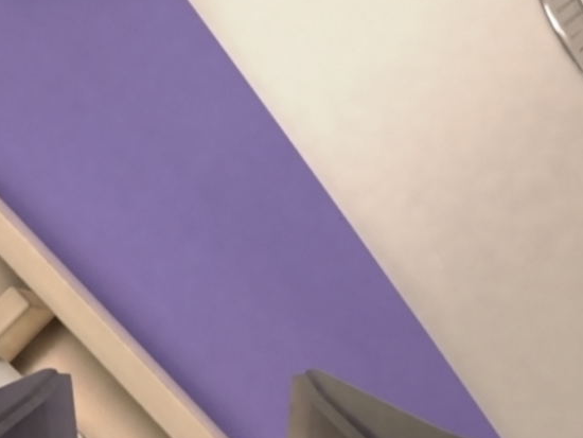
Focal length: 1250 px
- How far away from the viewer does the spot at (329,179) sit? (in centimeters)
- I'd say 27 cm.
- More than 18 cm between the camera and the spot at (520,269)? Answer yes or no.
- yes
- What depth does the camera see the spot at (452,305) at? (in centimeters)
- The depth is 26 cm.
